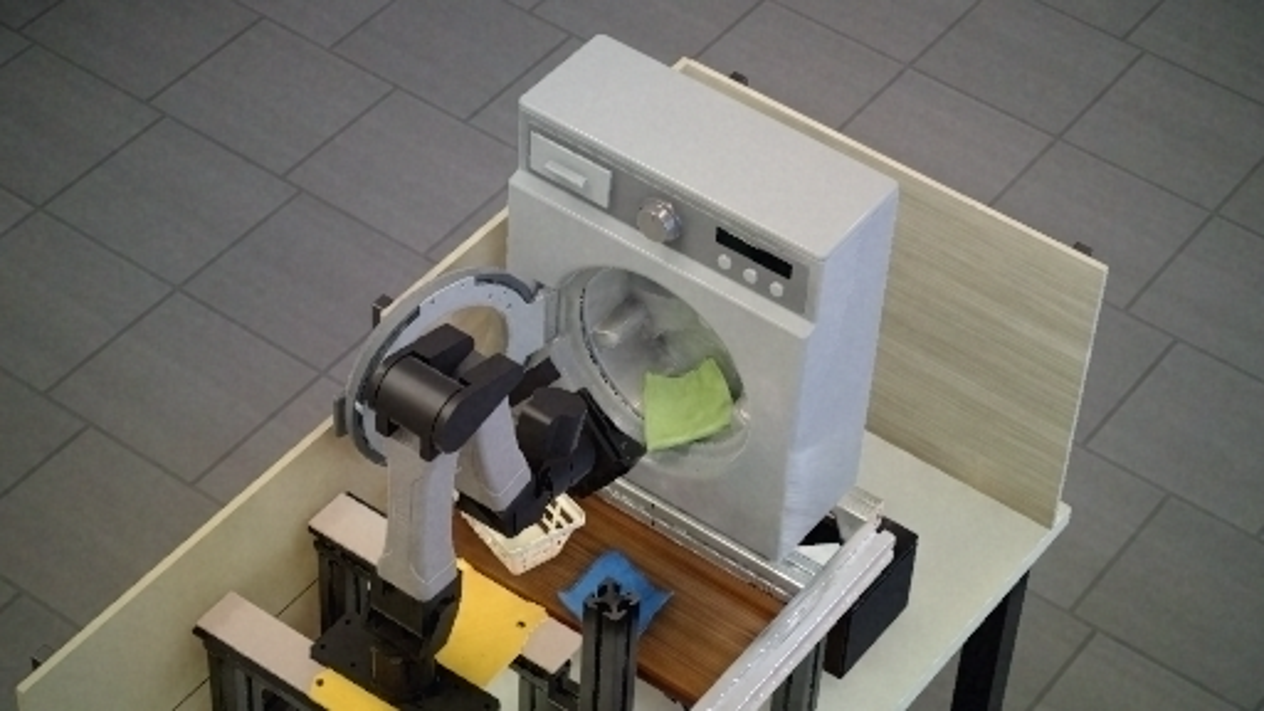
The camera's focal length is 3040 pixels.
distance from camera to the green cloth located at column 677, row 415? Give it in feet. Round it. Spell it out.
Eleven feet
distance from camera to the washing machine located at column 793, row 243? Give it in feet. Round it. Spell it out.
Ten feet
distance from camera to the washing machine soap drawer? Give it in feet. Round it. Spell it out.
Ten feet
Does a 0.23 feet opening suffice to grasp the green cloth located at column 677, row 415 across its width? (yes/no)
No
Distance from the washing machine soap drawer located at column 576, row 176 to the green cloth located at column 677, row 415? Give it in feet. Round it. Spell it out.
One foot
